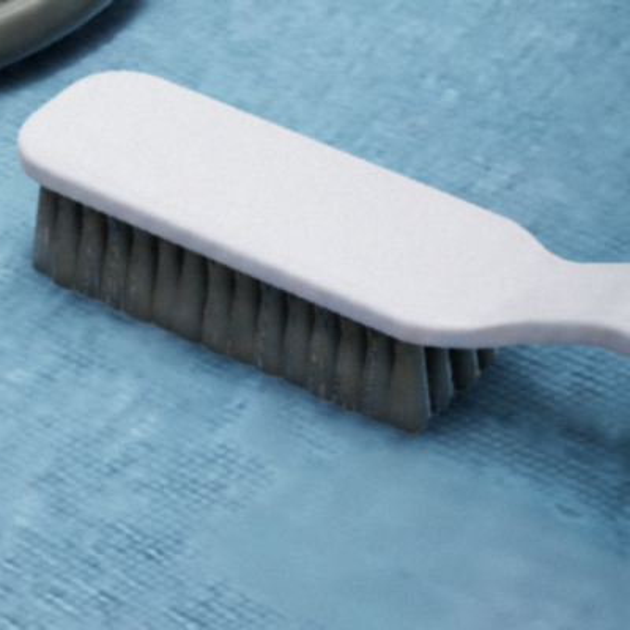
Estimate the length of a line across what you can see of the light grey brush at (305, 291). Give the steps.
Physical size ~ 4.4 cm
Opposite edges: (272, 376), (358, 157)
Size in the image = sqrt((358 - 272)**2 + (376 - 157)**2) = 235 px
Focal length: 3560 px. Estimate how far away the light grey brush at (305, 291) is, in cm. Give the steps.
Depth = focal length * physical size / size in the image = 3560 * 4.4 / 235 = 66.7 cm
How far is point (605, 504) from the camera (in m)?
0.625
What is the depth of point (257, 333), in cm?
65.3
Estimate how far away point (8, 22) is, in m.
0.726
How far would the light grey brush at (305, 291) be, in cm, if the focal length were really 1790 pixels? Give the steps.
Depth = focal length * physical size / size in the image = 1790 * 4.4 / 235 = 33.5 cm
